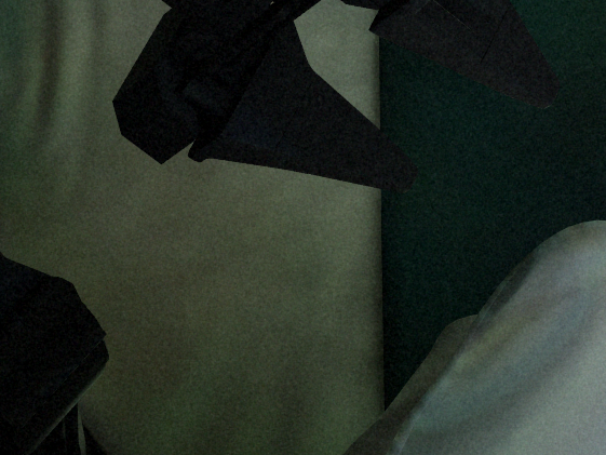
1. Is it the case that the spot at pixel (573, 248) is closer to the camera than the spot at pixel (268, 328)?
yep
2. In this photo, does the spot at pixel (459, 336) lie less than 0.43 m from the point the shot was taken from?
nope
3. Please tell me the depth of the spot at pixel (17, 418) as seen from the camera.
Looks like 1.17 m.
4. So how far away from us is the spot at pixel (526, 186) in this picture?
Roughly 1.39 m.
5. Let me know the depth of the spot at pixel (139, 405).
I'd estimate 1.33 m.
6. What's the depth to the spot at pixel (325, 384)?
1.33 m or so.
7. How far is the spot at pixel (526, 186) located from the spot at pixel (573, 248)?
Best guess: 0.45 m.
